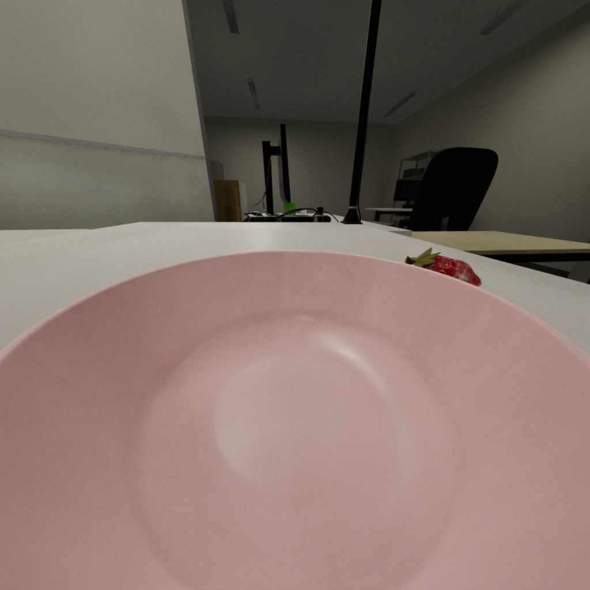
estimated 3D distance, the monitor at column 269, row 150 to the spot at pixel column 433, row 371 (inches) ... 49.1
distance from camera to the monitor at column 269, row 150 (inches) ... 41.6
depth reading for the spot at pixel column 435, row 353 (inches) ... 3.0
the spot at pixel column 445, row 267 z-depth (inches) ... 6.8
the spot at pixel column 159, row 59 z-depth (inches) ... 36.5
